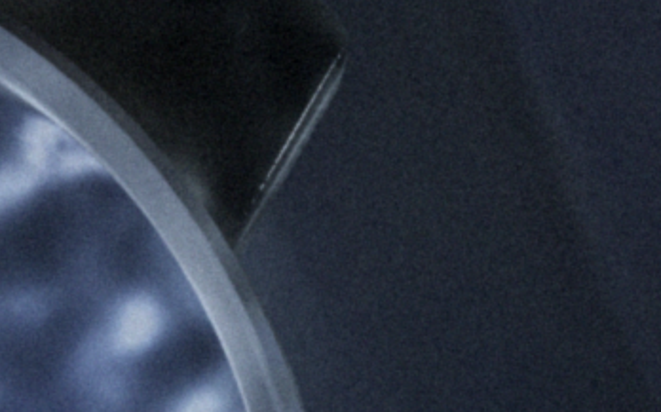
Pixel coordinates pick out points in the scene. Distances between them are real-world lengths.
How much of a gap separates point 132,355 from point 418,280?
0.130 feet

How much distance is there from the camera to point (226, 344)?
0.294 feet

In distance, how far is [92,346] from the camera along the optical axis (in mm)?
145

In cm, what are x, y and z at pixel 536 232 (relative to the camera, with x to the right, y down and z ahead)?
(2.8, 0.4, 15.2)

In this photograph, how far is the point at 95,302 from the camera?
0.15 m

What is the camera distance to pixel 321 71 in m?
0.10

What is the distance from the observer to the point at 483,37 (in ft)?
0.51

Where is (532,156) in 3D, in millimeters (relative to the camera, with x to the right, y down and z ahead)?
(27, -7, 152)

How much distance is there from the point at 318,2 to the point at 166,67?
0.048ft

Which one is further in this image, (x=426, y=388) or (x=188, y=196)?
(x=426, y=388)

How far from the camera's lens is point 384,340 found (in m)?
0.15

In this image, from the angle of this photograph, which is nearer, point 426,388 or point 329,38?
point 329,38

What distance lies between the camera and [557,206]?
15.1cm

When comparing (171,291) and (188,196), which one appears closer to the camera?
(188,196)

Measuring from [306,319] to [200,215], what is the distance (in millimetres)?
61

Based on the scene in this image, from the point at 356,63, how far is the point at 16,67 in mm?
70

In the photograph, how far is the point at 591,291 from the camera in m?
0.15

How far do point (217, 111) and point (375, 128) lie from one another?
0.06 m

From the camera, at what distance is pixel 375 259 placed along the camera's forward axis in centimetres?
15.1

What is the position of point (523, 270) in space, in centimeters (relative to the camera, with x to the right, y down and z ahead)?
(2.6, 0.9, 15.1)

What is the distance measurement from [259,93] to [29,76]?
0.064 ft
